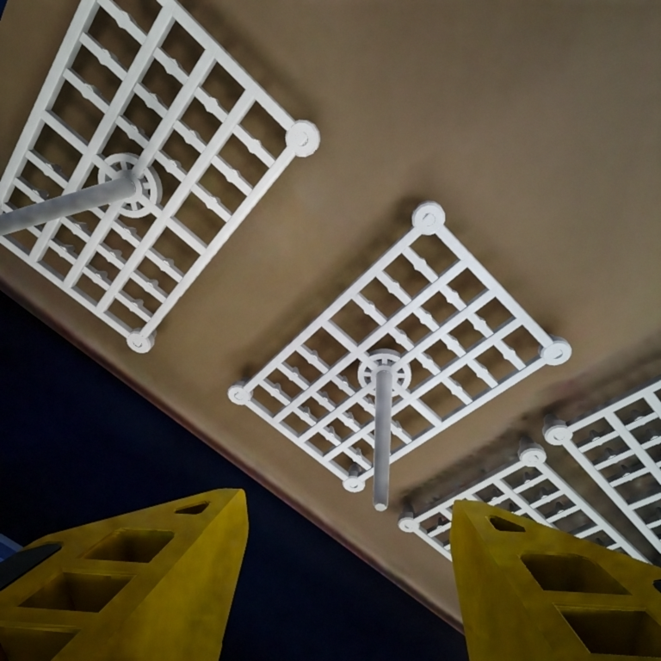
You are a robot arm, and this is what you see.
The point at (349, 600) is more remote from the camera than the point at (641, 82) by 96 mm.
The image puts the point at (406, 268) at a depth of 131 mm.
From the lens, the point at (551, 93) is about 105 mm away.
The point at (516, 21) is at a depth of 100 mm.
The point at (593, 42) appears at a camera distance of 100 mm.
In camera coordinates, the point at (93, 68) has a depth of 116 mm.
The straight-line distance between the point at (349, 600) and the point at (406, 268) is 162 mm.
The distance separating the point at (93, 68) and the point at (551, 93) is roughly 123 mm.
